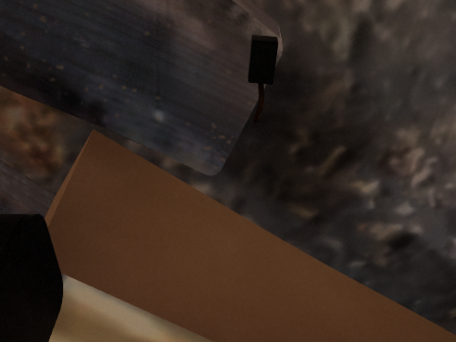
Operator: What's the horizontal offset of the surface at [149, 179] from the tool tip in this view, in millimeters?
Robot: Left: 42 millimeters.
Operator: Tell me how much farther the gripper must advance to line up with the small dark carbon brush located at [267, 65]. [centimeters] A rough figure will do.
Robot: 8 centimeters.
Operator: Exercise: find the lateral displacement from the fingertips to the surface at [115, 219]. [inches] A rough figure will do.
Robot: Left: 2 inches.
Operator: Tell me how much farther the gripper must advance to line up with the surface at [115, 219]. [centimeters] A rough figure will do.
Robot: 5 centimeters.
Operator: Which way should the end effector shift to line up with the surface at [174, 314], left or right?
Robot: Left.
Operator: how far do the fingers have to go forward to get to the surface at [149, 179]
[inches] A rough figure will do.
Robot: 3 inches.
